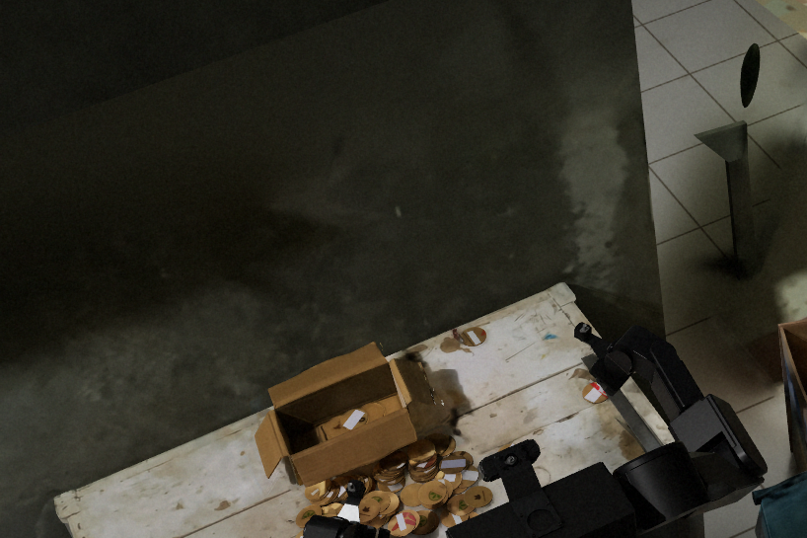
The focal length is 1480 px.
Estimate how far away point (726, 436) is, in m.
2.568
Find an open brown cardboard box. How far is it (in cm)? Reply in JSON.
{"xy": [341, 376], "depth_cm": 294.1}
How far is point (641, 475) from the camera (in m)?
2.214
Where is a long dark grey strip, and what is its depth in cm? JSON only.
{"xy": [627, 416], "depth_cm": 290.9}
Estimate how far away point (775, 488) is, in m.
3.026
